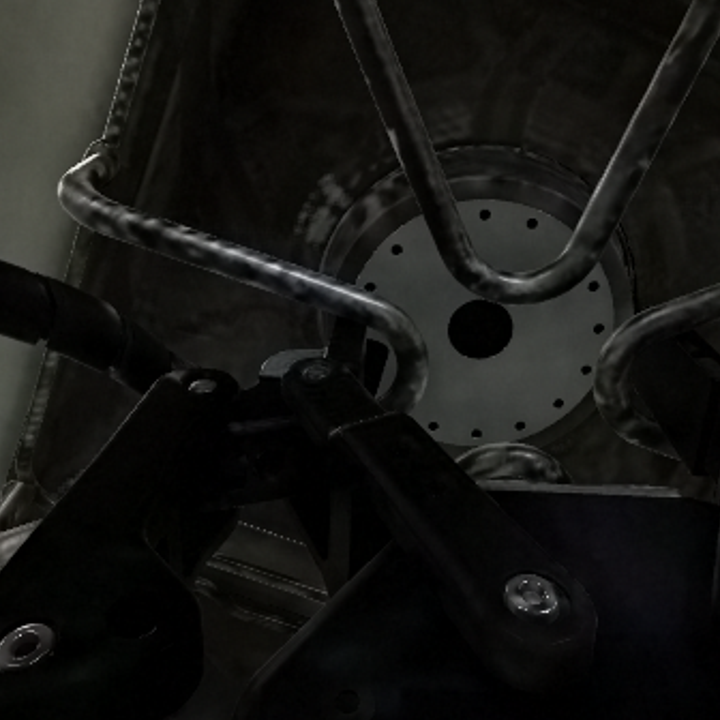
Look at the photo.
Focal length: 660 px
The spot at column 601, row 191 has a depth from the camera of 13 cm.
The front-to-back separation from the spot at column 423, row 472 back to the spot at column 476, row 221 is 8 cm.
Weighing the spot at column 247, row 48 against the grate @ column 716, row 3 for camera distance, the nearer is the grate @ column 716, row 3.
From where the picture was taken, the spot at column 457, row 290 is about 18 cm away.
